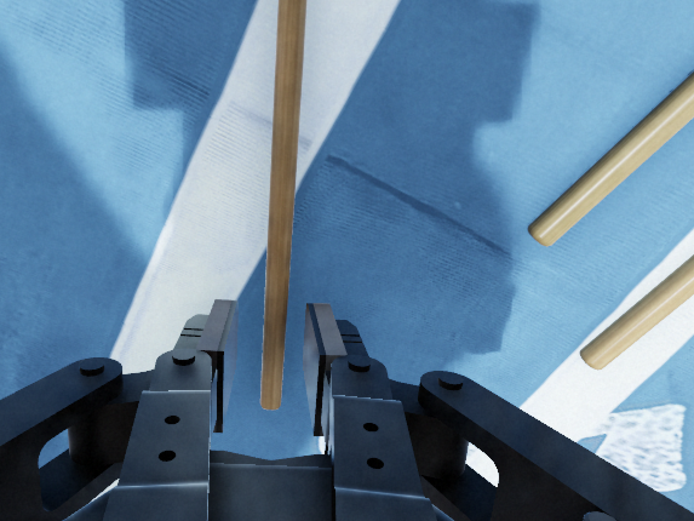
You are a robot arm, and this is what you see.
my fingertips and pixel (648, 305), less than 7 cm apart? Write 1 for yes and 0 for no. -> 0
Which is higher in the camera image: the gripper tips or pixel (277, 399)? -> the gripper tips
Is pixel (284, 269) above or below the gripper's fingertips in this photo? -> above
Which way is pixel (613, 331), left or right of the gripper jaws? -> right
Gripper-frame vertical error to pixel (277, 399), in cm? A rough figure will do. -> down by 3
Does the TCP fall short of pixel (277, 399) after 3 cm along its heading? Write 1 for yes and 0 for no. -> 0
